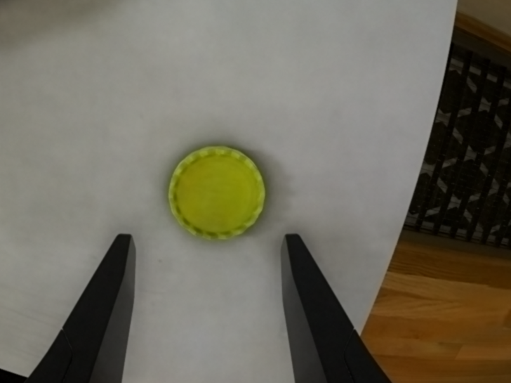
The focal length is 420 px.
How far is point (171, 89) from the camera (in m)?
0.138
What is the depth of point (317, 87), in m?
0.138
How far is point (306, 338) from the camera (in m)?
0.094
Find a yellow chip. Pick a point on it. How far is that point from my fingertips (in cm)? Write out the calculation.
Where the fingertips would meet: pixel (208, 243), depth ≈ 12.1 cm
Yellow chip: pixel (209, 180), depth ≈ 13.8 cm
Ahead = object depth - fingertip depth = 13.8 - 12.1 = 1.7 cm
Right of the fingertips ≈ 0.0 cm
Down from the fingertips ≈ -1.7 cm
Total distance = sqrt(ahead^2 + right^2 + down^2) = sqrt(1.7^2 + 0.0^2 + (-1.7)^2) = 2.4 cm
